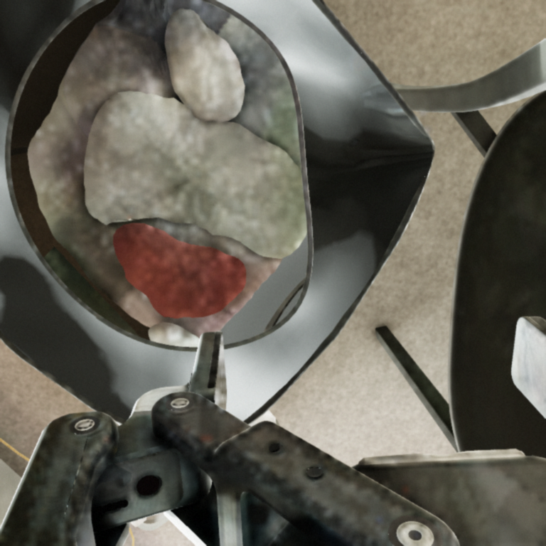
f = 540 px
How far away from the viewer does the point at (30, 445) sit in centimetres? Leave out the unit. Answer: 105.2
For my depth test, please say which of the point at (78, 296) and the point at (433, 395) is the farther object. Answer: point at (433, 395)
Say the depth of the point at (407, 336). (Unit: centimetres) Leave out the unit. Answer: 103.2
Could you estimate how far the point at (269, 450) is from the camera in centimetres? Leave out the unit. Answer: 8.9
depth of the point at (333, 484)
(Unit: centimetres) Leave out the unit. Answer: 8.1
